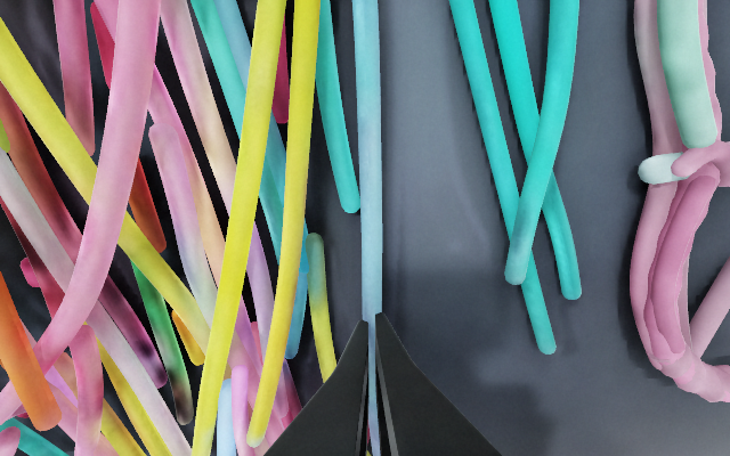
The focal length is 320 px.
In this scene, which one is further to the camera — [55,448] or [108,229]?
[55,448]

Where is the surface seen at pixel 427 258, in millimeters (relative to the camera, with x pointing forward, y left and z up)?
(112, -22, -11)

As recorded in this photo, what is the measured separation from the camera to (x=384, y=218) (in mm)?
107

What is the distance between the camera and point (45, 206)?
96 millimetres

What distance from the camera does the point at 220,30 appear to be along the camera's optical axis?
8.1 centimetres

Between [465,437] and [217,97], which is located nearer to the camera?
[465,437]

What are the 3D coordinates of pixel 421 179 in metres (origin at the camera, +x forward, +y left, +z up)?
(0.103, -0.018, 0.016)

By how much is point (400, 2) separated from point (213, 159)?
0.215 ft

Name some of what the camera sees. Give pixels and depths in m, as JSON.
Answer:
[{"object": "teal strand", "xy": [514, 39], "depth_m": 0.084}, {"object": "yellow strand", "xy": [226, 314], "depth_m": 0.094}]

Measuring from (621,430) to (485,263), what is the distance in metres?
0.105

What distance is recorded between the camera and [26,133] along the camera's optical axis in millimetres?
92

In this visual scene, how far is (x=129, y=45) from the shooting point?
0.067m

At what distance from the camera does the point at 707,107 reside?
0.269ft

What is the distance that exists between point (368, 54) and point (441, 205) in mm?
50

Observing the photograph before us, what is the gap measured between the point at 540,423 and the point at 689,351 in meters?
0.063

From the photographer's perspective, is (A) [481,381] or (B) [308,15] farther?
(A) [481,381]

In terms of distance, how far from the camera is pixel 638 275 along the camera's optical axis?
10.4 cm

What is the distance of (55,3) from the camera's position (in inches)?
3.05
